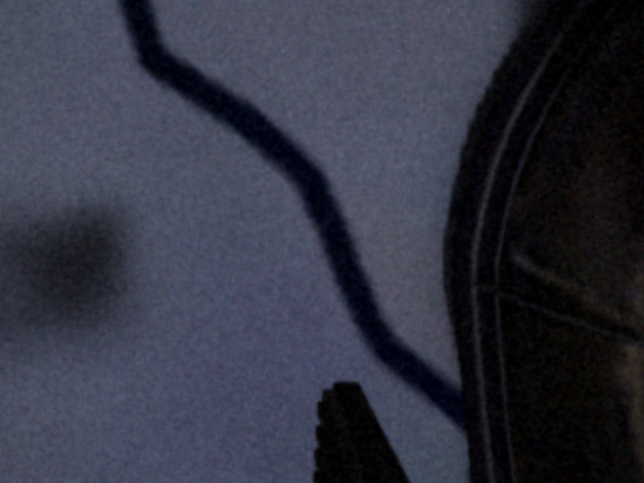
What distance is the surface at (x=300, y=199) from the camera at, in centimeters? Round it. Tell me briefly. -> Roughly 26cm.
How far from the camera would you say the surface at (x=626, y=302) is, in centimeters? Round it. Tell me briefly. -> Maybe 26cm.
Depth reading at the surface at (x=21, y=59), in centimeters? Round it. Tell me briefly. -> Somewhere near 25cm.
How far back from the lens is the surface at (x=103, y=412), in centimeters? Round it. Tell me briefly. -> Somewhere near 28cm.
